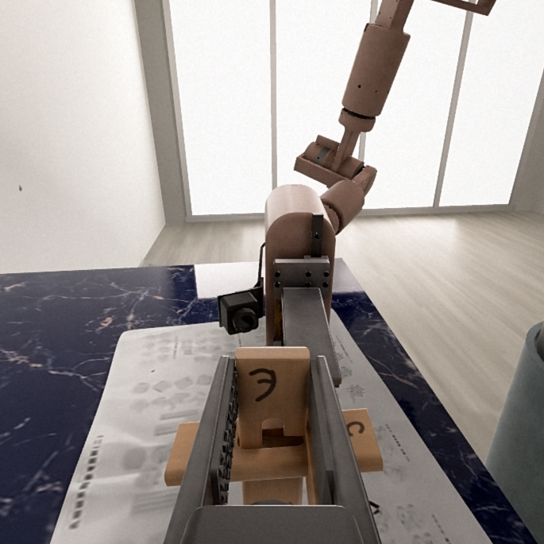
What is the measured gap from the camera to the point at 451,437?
1.021 ft

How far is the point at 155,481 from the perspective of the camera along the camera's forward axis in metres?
0.275

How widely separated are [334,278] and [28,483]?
471 mm

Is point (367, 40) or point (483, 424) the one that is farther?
point (483, 424)

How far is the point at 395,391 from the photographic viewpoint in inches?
14.33

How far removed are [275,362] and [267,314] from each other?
0.433 feet

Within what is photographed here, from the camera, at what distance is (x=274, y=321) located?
0.270 metres

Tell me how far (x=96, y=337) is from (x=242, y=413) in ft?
1.237

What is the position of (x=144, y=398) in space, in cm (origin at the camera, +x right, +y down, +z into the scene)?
(-12.7, 12.6, 35.6)

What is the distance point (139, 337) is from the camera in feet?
1.483

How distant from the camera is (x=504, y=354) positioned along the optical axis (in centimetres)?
162.0

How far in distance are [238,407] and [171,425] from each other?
211mm

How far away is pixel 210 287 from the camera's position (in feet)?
1.914

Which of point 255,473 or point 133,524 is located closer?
point 255,473

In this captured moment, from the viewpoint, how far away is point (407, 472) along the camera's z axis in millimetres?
279

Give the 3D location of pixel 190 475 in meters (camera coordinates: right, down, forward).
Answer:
(-0.022, 0.055, 0.096)

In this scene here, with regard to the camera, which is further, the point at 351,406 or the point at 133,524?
the point at 351,406

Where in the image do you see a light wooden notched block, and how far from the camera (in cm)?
(258,376), 13.9 cm
